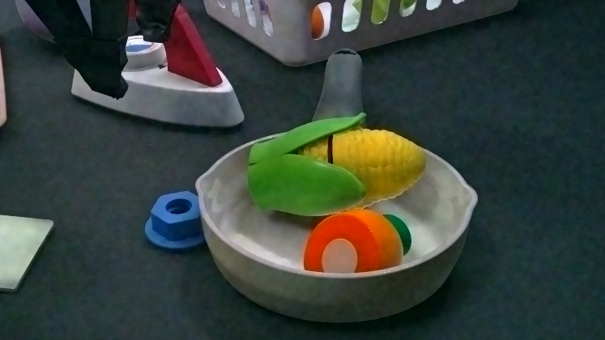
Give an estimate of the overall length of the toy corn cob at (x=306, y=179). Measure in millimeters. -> About 57 millimetres.
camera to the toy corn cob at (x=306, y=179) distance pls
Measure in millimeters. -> Depth: 319 millimetres.
